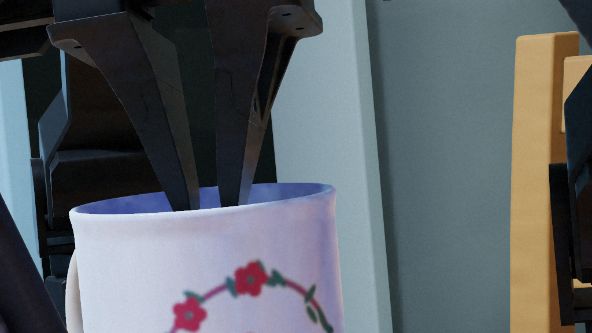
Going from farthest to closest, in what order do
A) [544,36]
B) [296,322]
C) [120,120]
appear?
[544,36] > [120,120] > [296,322]

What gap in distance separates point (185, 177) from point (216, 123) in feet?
0.068

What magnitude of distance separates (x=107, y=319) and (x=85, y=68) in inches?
15.74

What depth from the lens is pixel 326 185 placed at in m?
0.519

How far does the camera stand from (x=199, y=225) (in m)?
0.466

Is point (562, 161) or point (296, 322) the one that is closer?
point (296, 322)

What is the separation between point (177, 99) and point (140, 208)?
0.047 m

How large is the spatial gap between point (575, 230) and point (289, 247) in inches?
4.61

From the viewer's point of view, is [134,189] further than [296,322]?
Yes

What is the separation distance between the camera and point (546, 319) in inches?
46.67

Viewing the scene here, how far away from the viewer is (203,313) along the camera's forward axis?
1.538 feet

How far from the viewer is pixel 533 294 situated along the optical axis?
46.95 inches

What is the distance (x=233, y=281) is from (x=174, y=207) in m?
0.041

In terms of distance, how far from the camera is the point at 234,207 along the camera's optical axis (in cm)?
46.7

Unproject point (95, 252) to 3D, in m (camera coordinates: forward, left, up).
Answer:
(0.483, 0.063, -0.027)

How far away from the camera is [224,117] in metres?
0.492

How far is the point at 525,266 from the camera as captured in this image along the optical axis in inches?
47.15

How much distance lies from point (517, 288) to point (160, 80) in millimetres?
743

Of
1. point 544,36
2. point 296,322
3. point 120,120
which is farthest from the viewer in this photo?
point 544,36

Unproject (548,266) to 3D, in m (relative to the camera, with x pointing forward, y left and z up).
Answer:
(1.188, -0.196, -0.078)

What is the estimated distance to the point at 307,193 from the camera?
0.532 m

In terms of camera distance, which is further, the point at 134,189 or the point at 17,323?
the point at 134,189

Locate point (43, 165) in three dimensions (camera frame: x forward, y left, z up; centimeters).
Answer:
(91.7, 15.2, 0.1)
